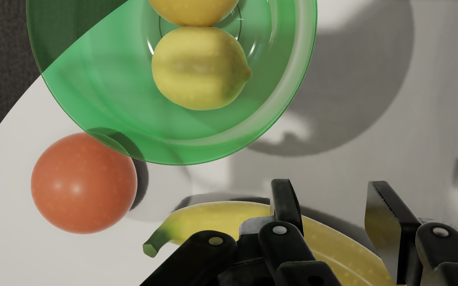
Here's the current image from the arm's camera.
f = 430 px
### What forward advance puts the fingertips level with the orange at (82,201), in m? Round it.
About 0.09 m.

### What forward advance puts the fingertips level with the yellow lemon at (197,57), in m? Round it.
About 0.10 m.

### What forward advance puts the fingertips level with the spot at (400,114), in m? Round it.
About 0.13 m.

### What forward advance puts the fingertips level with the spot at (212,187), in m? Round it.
About 0.15 m.

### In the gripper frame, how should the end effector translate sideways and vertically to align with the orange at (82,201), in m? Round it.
Left: 0.13 m and down: 0.05 m.

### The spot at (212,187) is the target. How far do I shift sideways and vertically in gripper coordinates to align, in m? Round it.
Left: 0.05 m and down: 0.06 m.

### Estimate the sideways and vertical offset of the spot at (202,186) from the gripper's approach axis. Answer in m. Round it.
Left: 0.06 m and down: 0.06 m.

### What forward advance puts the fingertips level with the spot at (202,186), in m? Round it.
About 0.15 m.

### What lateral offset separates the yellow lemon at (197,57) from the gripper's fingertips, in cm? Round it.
Left: 6 cm.

